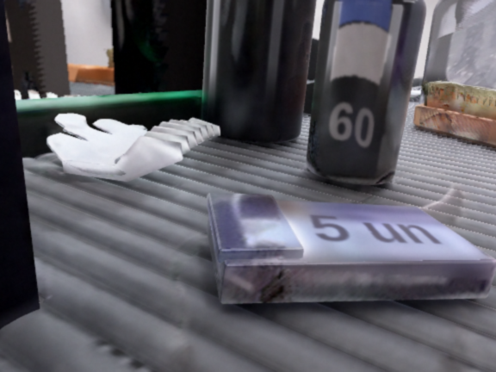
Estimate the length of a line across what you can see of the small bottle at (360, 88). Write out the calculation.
Actual span ≈ 3.4 cm
Edge pixels: (314, 84), (410, 94)
Span in the image = √((410 − 314)² + (94 − 84)²) = 97 px
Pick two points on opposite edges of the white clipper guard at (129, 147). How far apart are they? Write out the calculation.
Actual span ≈ 4.5 cm
Edge pixels: (48, 145), (189, 150)
Span in the image = √((189 − 48)² + (150 − 145)²) = 141 px
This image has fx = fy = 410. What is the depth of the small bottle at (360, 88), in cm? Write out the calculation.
Distance = focal length × actual span ÷ span in the image = 410 × 3.4 ÷ 97 = 14.4 cm
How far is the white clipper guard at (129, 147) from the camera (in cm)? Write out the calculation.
Distance = focal length × actual span ÷ span in the image = 410 × 4.5 ÷ 141 = 13.1 cm
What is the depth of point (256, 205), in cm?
9.3
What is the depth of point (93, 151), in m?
0.138
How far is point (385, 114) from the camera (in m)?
0.142
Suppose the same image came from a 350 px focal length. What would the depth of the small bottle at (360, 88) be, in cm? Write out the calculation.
Distance = focal length × actual span ÷ span in the image = 350 × 3.4 ÷ 97 = 12.3 cm
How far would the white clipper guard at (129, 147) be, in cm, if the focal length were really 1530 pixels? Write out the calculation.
Distance = focal length × actual span ÷ span in the image = 1530 × 4.5 ÷ 141 = 48.8 cm
